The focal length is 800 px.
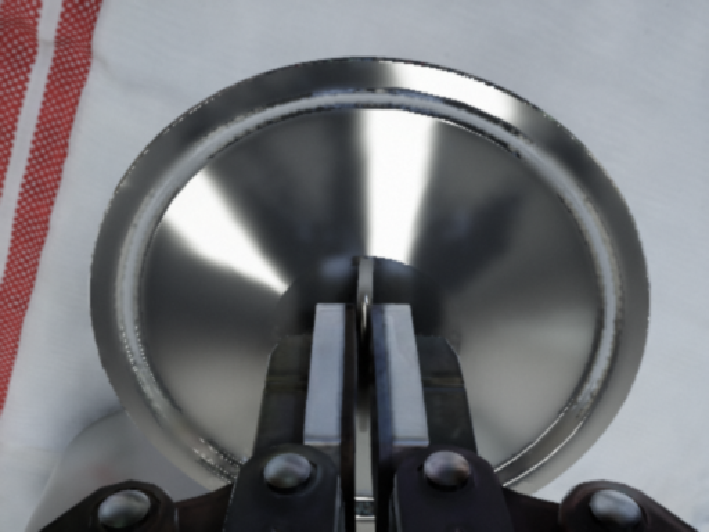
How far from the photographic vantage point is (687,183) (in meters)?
0.217

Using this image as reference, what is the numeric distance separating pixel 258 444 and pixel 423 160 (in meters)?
0.052

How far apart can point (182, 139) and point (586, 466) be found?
194 millimetres

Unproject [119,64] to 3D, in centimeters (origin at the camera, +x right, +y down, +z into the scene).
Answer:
(-6.0, -5.1, 20.3)

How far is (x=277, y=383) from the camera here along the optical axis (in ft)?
0.389

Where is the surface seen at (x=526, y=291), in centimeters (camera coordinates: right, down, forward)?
(3.0, 0.4, 13.9)

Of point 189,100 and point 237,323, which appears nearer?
point 237,323

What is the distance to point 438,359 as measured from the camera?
0.123m

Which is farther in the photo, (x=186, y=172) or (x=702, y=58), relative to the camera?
(x=702, y=58)

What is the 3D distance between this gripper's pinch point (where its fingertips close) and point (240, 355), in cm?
2.4

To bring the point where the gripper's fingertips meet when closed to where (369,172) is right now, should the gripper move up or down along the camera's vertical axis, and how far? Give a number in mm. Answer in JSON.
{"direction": "up", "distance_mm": 30}

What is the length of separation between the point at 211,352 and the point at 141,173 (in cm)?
3.7

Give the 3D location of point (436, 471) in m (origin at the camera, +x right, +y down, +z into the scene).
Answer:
(0.010, 0.024, 0.093)

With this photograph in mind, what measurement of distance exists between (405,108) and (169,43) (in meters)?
0.097

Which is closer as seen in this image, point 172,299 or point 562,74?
point 172,299

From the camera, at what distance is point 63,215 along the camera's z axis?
0.224 meters

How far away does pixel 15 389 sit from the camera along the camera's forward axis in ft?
0.833

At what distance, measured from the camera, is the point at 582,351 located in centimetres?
14.6

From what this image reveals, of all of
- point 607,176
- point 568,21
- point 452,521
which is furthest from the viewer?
point 568,21

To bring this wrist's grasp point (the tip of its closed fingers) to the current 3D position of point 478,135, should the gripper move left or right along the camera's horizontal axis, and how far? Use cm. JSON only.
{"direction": "right", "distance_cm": 1.8}

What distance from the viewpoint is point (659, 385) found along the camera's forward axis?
24.9 centimetres

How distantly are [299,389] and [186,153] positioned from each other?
4.2 cm

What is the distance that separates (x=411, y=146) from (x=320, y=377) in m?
0.041

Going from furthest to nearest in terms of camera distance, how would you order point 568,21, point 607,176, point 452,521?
1. point 568,21
2. point 607,176
3. point 452,521

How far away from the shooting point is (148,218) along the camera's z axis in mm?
136

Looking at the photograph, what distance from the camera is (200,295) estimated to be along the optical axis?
14.2 cm

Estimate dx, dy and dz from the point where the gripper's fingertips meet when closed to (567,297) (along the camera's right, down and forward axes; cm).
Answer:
(3.6, -0.9, 0.2)
